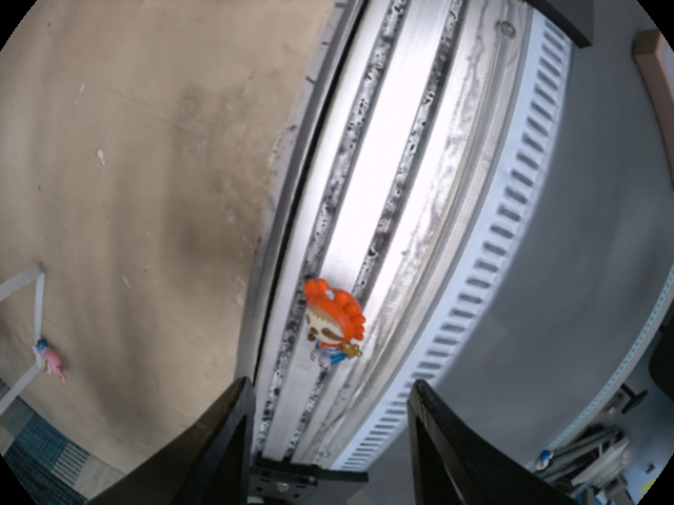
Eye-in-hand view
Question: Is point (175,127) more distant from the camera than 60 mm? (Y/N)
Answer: Y

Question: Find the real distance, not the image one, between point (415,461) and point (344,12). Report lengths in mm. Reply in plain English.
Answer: It's about 193 mm.

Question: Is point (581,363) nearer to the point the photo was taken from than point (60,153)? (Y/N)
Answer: N

